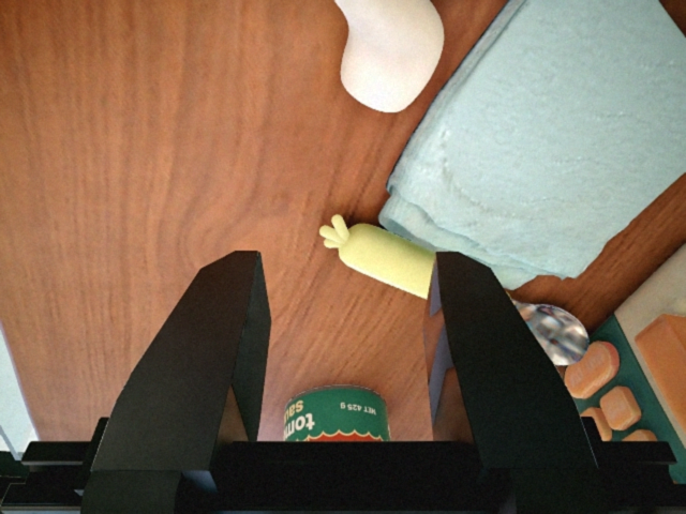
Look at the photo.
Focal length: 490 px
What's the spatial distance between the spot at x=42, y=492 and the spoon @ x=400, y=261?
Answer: 148 mm.
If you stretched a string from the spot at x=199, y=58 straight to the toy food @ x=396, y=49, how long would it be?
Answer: 63 mm.
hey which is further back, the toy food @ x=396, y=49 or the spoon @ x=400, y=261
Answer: The spoon.
